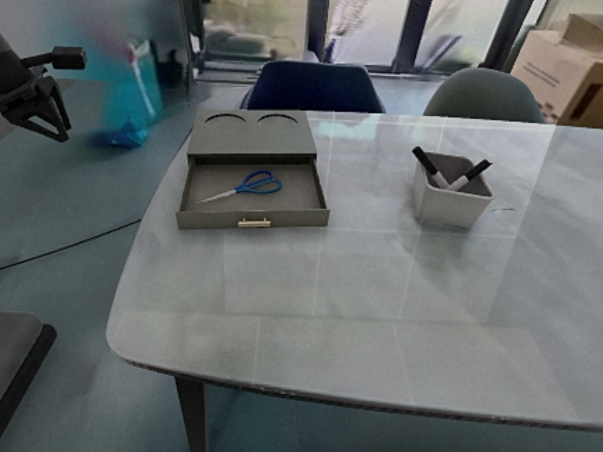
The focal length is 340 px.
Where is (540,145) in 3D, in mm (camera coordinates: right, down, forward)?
(542, -189, 813)

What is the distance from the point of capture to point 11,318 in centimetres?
94.9

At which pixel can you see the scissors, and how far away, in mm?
(242, 187), 601 mm

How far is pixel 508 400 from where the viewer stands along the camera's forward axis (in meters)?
0.40

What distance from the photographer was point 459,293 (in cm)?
49.2

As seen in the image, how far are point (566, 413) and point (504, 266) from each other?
0.20 metres

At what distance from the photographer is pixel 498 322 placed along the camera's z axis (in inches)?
18.32

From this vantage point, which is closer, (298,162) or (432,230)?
(432,230)

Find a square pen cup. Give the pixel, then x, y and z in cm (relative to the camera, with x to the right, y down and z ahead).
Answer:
(436, 209), at (21.2, -3.0, 56.7)

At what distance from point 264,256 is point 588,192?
636mm

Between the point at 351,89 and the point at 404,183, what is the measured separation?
0.36m

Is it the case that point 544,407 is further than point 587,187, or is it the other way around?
point 587,187

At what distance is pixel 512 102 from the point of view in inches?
38.66

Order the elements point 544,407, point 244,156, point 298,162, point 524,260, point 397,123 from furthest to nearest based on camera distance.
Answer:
1. point 397,123
2. point 298,162
3. point 244,156
4. point 524,260
5. point 544,407

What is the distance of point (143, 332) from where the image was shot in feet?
1.34

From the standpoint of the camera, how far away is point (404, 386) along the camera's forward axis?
15.64 inches

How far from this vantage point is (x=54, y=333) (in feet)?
3.45

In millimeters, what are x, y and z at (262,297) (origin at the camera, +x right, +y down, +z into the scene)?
(-54, 91, 457)

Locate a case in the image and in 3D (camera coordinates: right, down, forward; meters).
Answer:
[227,137], at (-0.148, -0.175, 0.650)

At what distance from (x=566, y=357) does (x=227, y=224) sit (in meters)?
0.46
